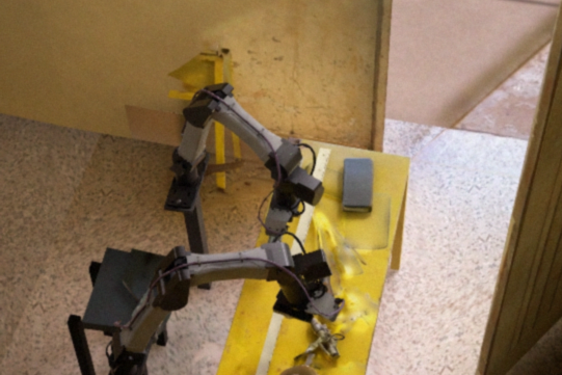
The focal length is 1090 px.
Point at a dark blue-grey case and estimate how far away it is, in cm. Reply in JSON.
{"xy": [362, 175], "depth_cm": 304.6}
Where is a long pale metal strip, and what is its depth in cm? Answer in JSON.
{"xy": [271, 338], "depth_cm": 277.0}
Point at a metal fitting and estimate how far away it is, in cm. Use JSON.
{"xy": [326, 335], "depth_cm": 275.5}
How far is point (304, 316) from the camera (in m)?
2.59
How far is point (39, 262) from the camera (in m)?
3.56
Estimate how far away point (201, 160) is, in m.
2.98
